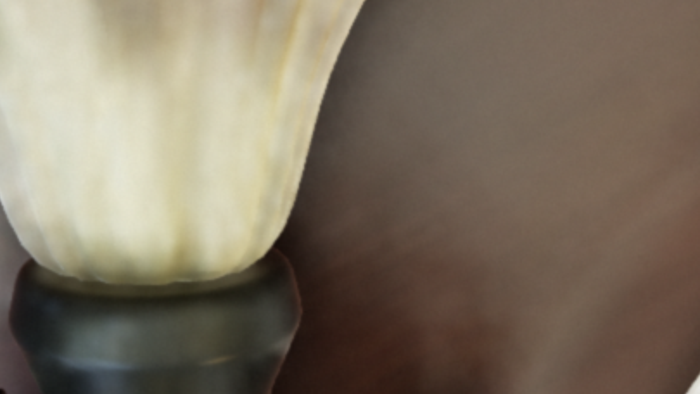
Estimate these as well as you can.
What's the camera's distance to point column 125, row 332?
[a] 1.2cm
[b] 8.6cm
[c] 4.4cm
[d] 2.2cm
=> b
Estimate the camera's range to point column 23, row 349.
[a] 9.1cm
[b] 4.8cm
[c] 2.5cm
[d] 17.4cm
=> a
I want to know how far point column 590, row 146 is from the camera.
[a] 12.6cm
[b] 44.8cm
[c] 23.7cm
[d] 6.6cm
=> a
